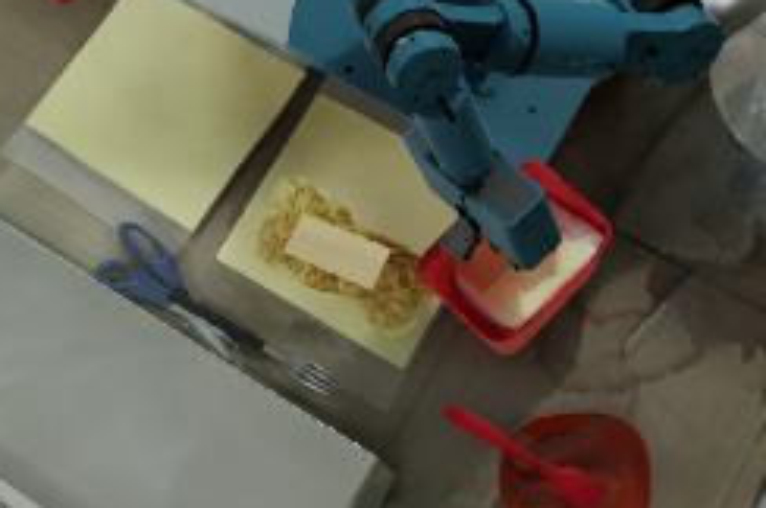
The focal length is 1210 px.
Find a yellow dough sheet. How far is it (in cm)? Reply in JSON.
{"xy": [189, 117], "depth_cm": 131.7}
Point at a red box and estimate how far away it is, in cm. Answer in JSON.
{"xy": [434, 264], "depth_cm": 115.9}
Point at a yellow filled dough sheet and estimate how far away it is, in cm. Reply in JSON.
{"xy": [403, 205], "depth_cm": 126.9}
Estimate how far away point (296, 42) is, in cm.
200.5
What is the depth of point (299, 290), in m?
1.248
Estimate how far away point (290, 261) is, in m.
1.251
